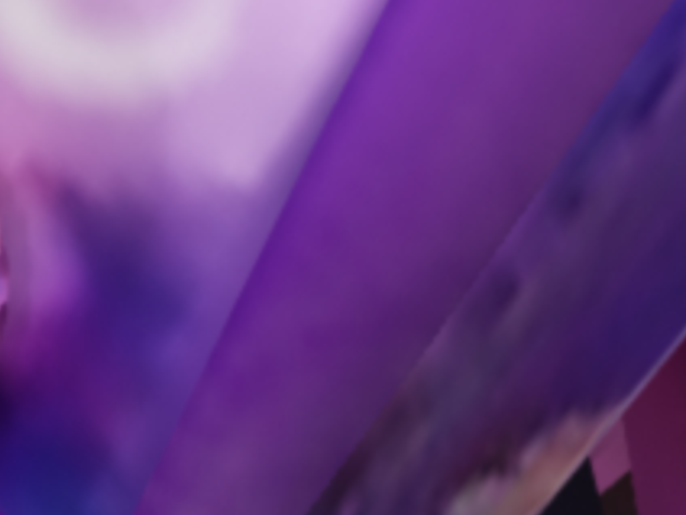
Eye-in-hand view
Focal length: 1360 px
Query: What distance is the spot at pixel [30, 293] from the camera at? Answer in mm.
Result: 189 mm.
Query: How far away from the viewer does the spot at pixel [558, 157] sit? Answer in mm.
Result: 111 mm.
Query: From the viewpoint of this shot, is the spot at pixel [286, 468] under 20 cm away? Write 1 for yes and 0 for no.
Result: 1
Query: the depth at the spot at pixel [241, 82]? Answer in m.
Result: 0.175 m.
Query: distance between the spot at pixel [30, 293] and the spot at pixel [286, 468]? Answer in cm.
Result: 6.6 cm.
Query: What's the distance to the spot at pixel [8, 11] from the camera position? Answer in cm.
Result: 18.5 cm.
